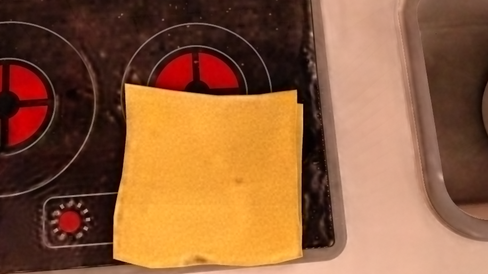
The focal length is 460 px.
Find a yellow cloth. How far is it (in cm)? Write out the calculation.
Position in the image: (212, 206)
Opposite edges: (122, 175), (301, 179)
Size in the image = sqrt((301 - 122)**2 + (179 - 175)**2) = 179 px
True size ~ 10.3 cm
Distance from the camera = focal length * true size / size in the image = 460 * 10.3 / 179 = 26.5 cm
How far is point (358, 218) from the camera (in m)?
0.277
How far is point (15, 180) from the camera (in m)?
0.268
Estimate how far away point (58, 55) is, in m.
0.282
